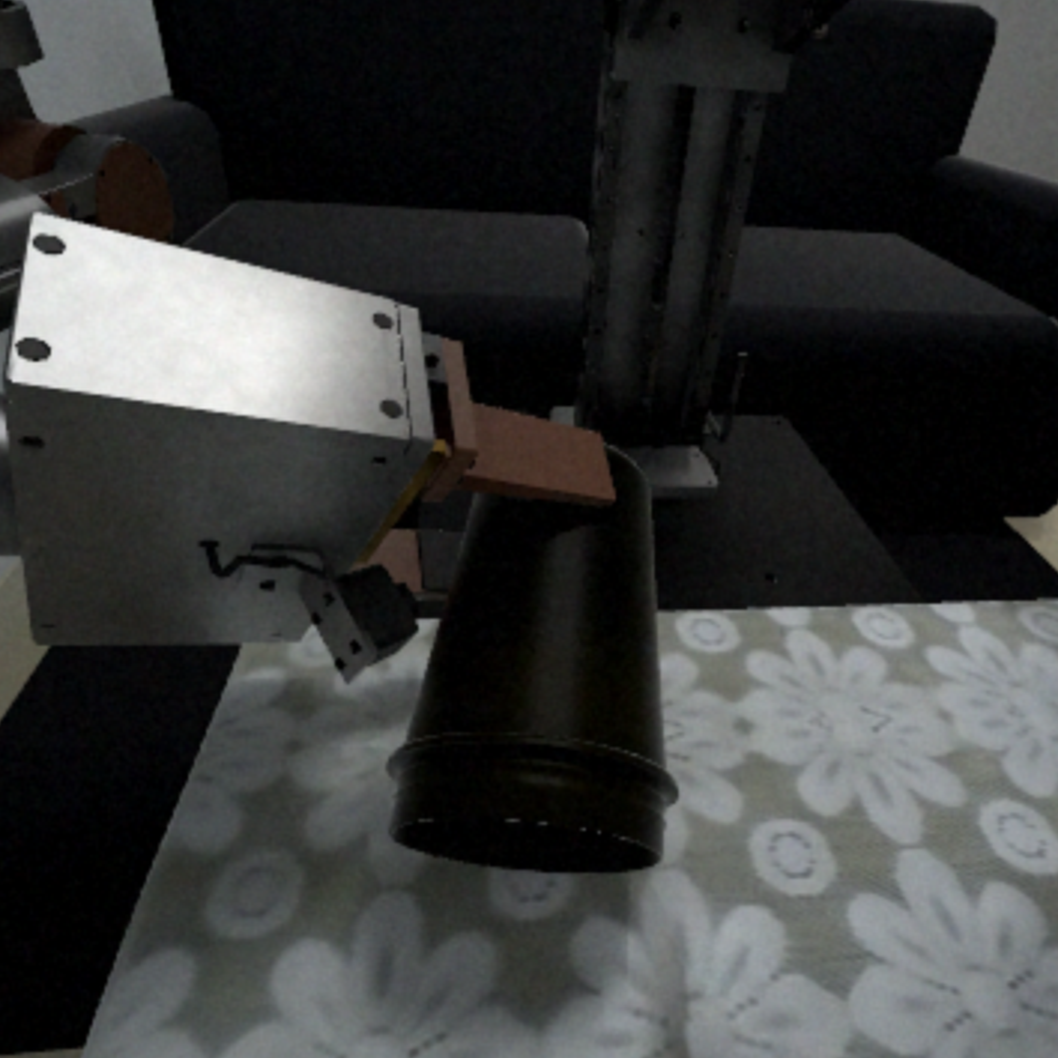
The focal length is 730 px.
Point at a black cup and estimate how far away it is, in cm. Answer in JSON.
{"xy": [551, 700], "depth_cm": 20.0}
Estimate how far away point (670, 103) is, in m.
0.64
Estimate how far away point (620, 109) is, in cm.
61.0
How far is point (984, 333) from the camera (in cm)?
119.0
